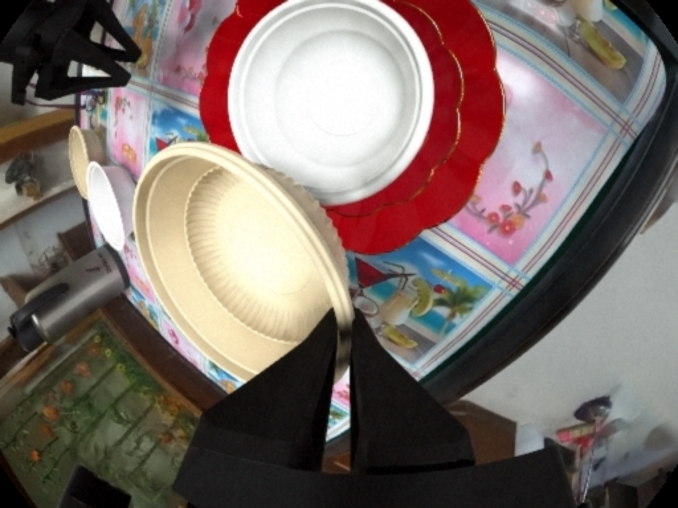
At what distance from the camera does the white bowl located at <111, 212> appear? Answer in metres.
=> 0.375 metres
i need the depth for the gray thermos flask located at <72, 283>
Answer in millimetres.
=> 383 millimetres
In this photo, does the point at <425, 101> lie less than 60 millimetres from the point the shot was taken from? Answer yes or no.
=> no
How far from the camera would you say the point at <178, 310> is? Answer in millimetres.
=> 167 millimetres
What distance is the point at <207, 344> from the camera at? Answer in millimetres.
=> 169 millimetres
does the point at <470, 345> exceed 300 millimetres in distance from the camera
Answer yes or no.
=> no
